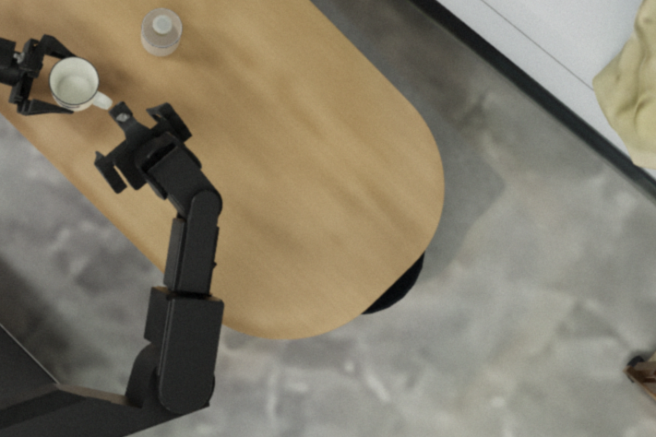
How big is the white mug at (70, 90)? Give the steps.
Physical size ≈ 7.9 cm
Edges: (54, 99), (98, 77)
Apparent size = √((98 − 54)² + (99 − 77)²) = 49 px
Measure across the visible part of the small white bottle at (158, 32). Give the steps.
Physical size ≈ 6.7 cm
Edges: (141, 32), (181, 32)
Apparent size = 181 − 141 = 40 px
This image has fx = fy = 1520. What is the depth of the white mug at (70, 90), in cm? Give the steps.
Depth = focal length × physical size ÷ apparent size = 1520 × 7.9 ÷ 49 = 245.1 cm
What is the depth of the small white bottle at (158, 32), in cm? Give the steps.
Depth = focal length × physical size ÷ apparent size = 1520 × 6.7 ÷ 40 = 254.6 cm
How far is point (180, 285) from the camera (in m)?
2.190
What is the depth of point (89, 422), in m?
2.137
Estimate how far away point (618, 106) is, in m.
2.745
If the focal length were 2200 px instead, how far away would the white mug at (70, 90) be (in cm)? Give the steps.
Depth = focal length × physical size ÷ apparent size = 2200 × 7.9 ÷ 49 = 354.7 cm
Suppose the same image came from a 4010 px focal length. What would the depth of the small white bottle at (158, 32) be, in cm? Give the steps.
Depth = focal length × physical size ÷ apparent size = 4010 × 6.7 ÷ 40 = 671.7 cm
